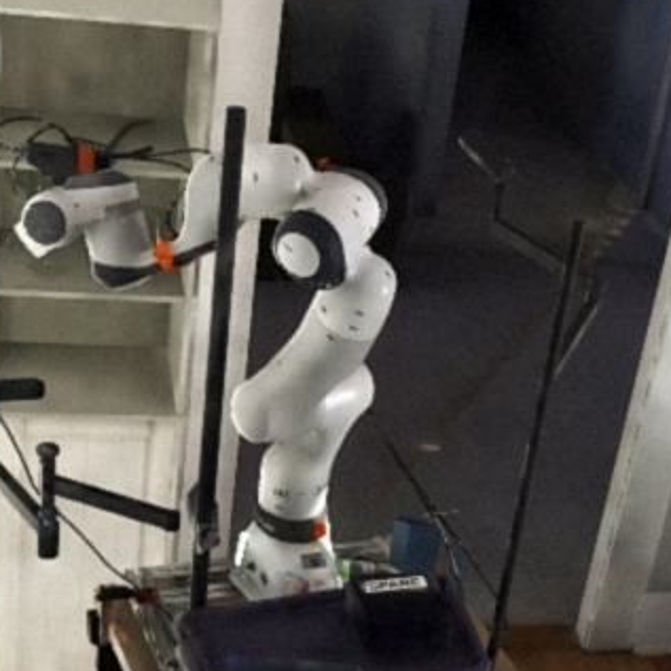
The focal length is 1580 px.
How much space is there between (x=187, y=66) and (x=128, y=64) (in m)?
0.112

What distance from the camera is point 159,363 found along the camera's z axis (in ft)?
10.779

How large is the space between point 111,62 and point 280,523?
102.0 centimetres

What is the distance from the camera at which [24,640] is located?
3.300m

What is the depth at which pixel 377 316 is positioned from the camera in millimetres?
2341

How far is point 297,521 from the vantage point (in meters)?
2.553

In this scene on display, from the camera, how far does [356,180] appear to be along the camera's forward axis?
2.342 meters

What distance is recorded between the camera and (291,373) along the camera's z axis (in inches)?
95.23

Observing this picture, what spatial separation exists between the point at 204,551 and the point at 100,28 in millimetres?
1155

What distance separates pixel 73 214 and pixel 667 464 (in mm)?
1832

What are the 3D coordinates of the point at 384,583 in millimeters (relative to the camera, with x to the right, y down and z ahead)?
(72, 370, 2348)

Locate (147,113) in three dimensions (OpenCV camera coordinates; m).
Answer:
(-0.362, -0.427, 3.117)

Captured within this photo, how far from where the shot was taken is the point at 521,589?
164.73 inches

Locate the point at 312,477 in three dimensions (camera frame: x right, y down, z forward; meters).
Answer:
(-0.037, 0.227, 2.529)

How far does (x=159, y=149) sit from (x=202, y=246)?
2.034ft

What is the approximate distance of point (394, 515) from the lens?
4.436 metres

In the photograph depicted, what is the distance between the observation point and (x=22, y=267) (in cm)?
302.3
